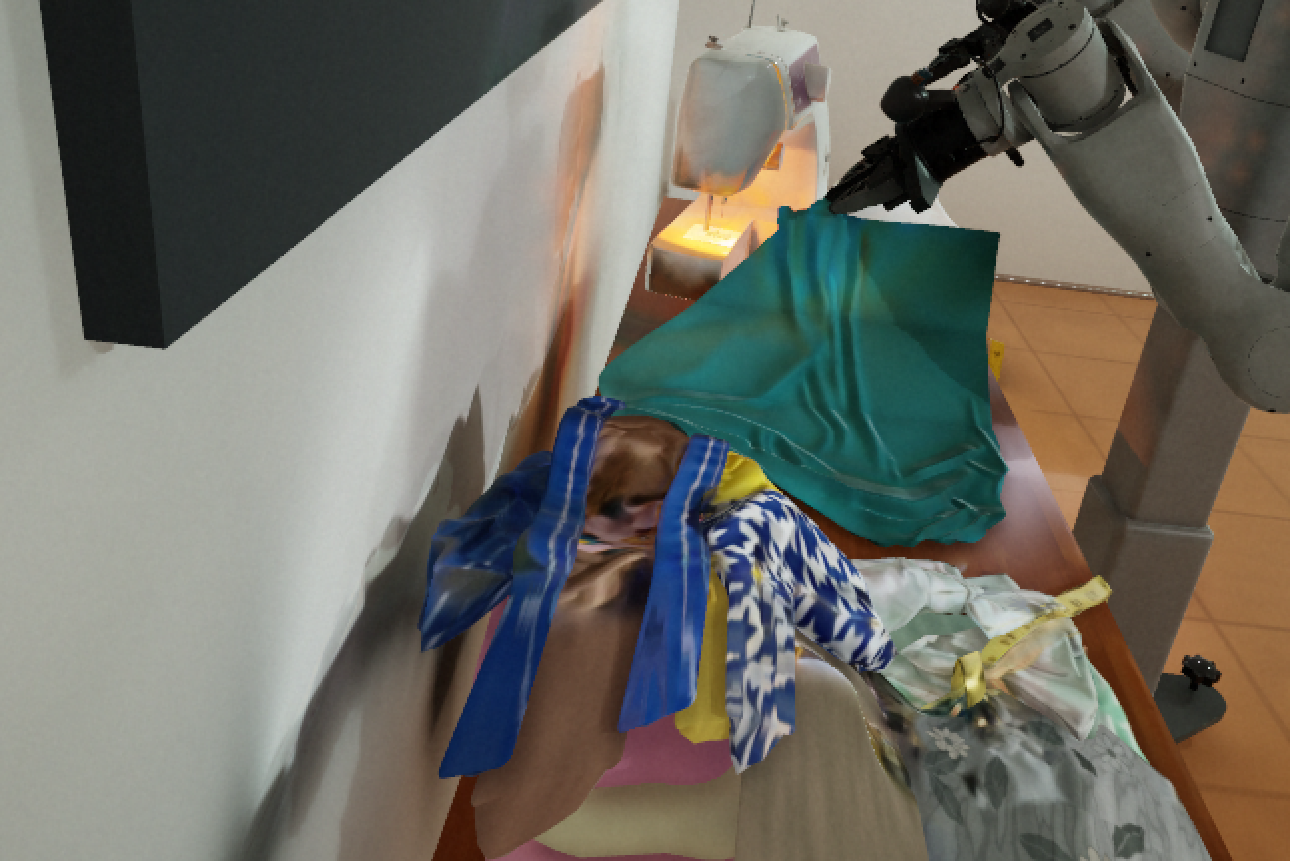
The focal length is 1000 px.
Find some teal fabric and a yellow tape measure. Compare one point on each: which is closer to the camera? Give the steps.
Teal fabric: pixel (895, 348), depth ≈ 103.8 cm
Yellow tape measure: pixel (973, 668), depth ≈ 61.3 cm
Compare the depths: 61.3 < 103.8
Closer: yellow tape measure
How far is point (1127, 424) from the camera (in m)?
1.207
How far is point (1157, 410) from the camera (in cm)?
113.7
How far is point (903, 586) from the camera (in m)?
0.662
